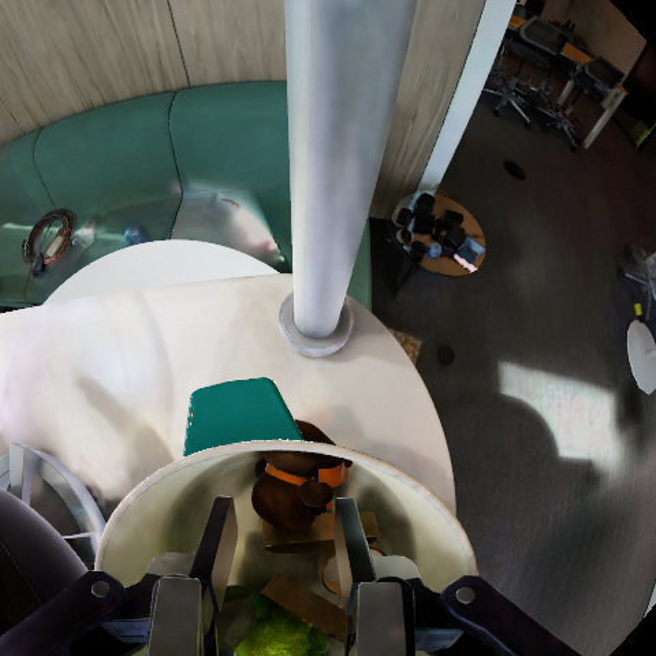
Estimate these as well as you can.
How far is pixel (228, 494) from my fingertips? Measure in cm.
3.9

How far should you strafe to line up with pixel (123, 438)? Measure in cm. Use signs: + is left.
+9.9

How far in front of the end effector tip, along its axis, is pixel (284, 384)? Measure in cm.
7.7

Verify: TCP axis passes within 5 centimeters of pixel (284, 384). True or false?
true

How far must you still advance to be level with pixel (123, 438)? Measure in cm.
6.1

